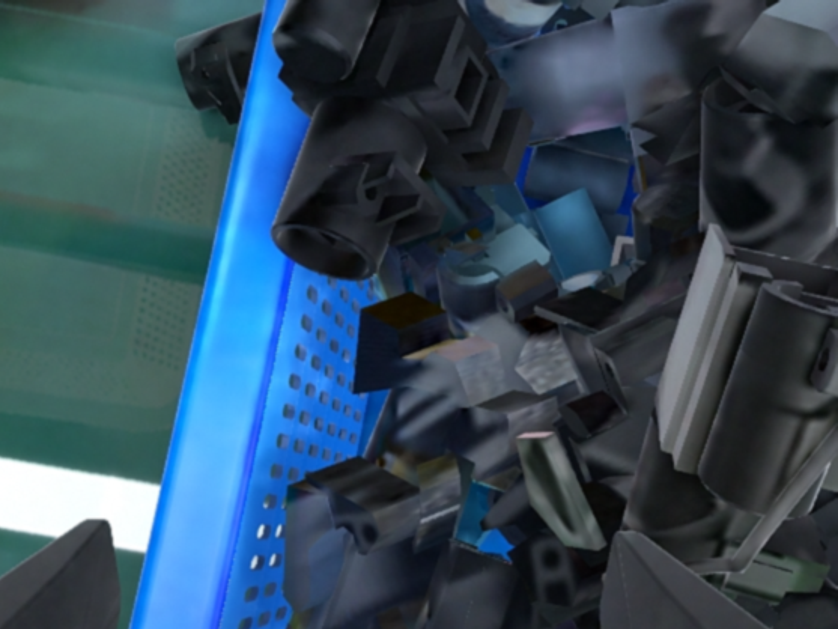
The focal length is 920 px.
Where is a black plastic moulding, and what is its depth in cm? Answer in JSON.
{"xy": [340, 217], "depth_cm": 19.9}
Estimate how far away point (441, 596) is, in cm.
20.7
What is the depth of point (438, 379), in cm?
21.6
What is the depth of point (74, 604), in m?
0.099
